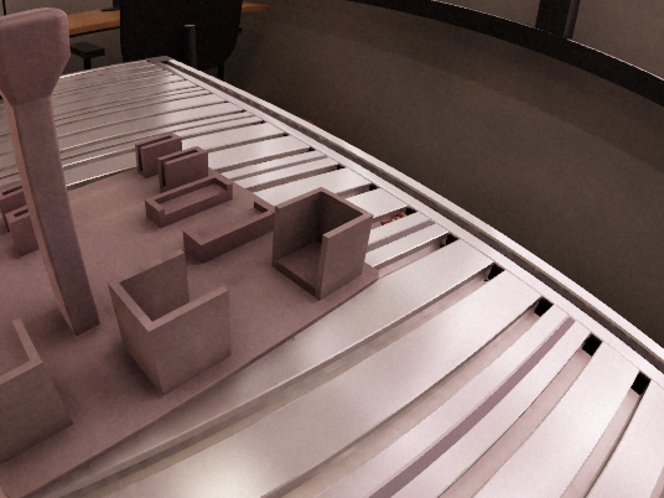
Input: Which one is less deep in the scene, the parts holder tray seen at (165, 244) or pixel (171, 390)?
Output: pixel (171, 390)
Input: ok so pixel (62, 284) and pixel (643, 297), which one is further away from the camera in this shot
Output: pixel (643, 297)
Input: Which has more distance from the camera: pixel (135, 394) or pixel (582, 235)?
Output: pixel (582, 235)
Input: From where this photo was taken, how far away is pixel (347, 399)?
Output: 185 millimetres
Input: depth from camera for pixel (375, 388)
Output: 192 millimetres
Input: Distance, the parts holder tray seen at (165, 244) to pixel (171, 390)?
Output: 106 millimetres
